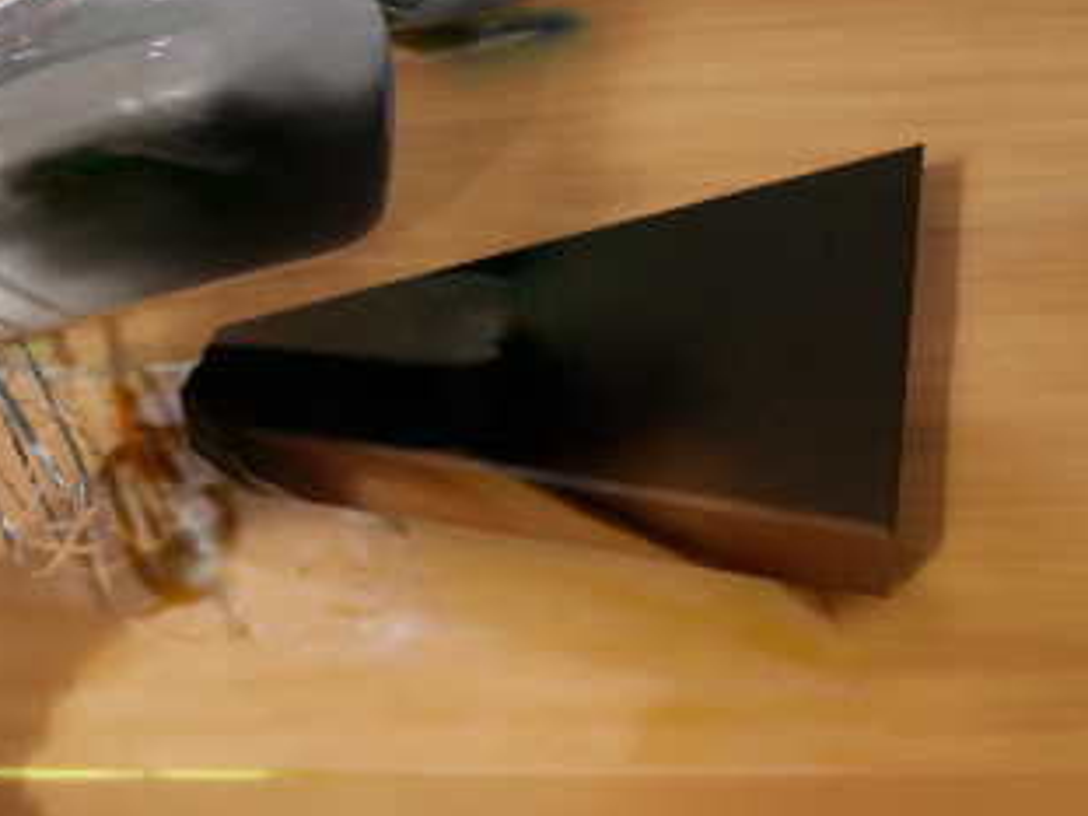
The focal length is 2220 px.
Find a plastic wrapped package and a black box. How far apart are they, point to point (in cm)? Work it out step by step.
Plastic wrapped package: pixel (176, 96), depth ~ 88.0 cm
Black box: pixel (708, 429), depth ~ 81.3 cm
Gap across the image ~ 23.8 cm
Depth gap = 88.0 - 81.3 = 6.7 cm
Distance = sqrt(gap across the image**2 + depth gap**2) = sqrt(23.8**2 + 6.7**2) = 24.7 cm
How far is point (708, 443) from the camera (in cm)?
80.8
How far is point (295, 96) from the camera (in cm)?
87.5
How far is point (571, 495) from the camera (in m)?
0.807
